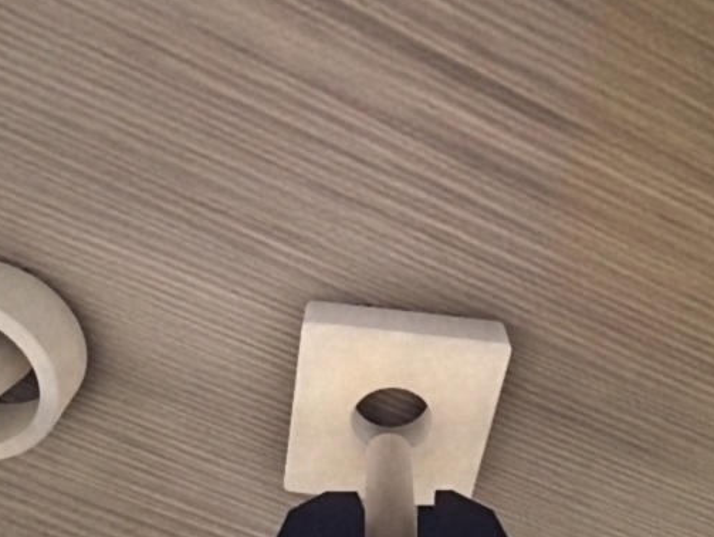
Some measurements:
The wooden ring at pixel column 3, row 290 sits 14.4 centimeters from the camera.
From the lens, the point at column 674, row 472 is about 17.1 centimeters away.
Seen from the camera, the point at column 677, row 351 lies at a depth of 15.7 centimeters.
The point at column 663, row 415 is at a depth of 16.4 centimeters.
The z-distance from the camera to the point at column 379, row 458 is 13.4 centimeters.
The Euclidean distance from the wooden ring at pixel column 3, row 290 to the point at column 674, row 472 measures 15.7 centimeters.
